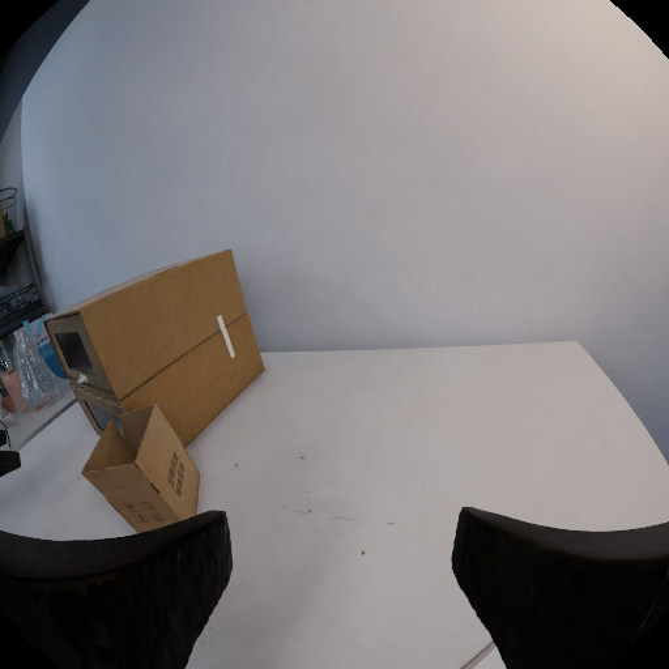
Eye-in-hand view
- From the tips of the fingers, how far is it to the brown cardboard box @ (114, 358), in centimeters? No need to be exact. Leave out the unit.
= 40
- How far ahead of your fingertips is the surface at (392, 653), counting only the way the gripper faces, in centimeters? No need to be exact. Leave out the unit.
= 10
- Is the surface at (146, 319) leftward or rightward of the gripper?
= left
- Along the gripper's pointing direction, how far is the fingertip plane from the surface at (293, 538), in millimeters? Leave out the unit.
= 228
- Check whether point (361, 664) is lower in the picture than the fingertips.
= yes
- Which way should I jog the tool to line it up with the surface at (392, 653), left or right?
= right
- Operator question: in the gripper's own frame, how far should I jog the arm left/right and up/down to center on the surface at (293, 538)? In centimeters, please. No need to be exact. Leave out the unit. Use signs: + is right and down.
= (-5, 14)
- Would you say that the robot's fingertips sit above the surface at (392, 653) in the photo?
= yes
